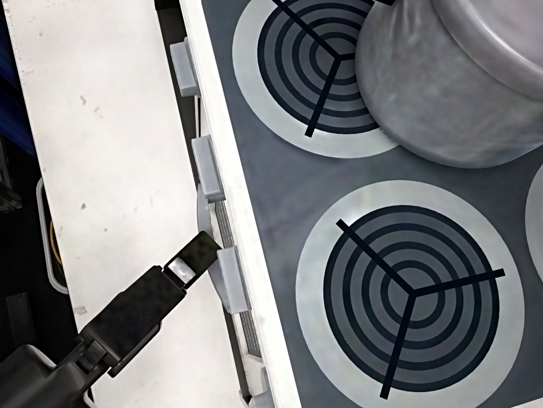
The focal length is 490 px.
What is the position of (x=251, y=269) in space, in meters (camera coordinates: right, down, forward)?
(-0.010, 0.031, 0.234)

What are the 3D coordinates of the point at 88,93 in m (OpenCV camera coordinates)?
(-0.298, -0.180, 0.796)

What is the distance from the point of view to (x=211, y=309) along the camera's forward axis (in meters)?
0.731

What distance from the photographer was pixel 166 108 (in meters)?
0.807

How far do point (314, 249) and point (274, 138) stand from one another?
0.200 ft

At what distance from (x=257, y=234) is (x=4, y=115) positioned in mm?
1249

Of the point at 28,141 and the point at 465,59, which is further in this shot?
the point at 28,141

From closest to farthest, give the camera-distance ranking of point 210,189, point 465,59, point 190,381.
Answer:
point 465,59, point 210,189, point 190,381

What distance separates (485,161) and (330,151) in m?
0.078

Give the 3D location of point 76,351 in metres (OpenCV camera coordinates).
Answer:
(-0.111, 0.084, 0.279)

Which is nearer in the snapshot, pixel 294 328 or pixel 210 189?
pixel 294 328

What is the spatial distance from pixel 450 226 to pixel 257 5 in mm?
160

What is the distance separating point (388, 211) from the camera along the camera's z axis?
25.1cm

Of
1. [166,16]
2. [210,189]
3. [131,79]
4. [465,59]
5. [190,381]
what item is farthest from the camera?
[131,79]

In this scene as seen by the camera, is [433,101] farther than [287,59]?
No

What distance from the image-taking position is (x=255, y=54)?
0.265 m

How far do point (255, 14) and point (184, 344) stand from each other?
55.2cm

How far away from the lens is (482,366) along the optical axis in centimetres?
23.6

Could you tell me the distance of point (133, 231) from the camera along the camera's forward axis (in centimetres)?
74.7

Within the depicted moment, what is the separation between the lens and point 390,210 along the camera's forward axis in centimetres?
25.1

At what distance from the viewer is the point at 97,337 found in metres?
0.258

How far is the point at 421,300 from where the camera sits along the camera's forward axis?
0.241 meters

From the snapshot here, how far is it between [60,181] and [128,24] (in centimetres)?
29.8
